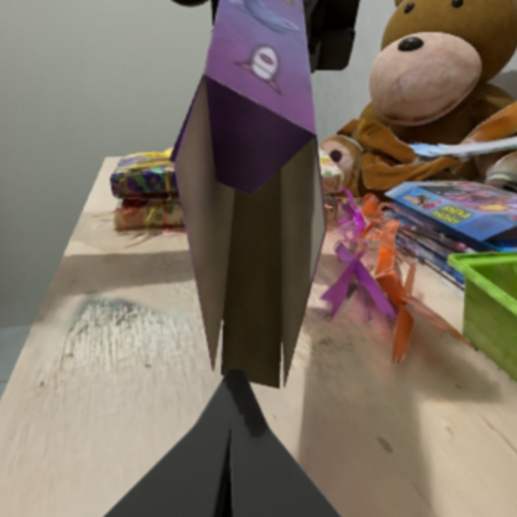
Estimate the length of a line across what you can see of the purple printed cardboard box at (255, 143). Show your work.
Actual size ≈ 3.9 cm
Opposite edges: (171, 153), (316, 137)
Size in pixels = √((316 − 171)² + (153 − 137)²) = 146 px
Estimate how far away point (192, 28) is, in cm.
133.3
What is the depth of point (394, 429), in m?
0.230
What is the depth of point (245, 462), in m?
0.064
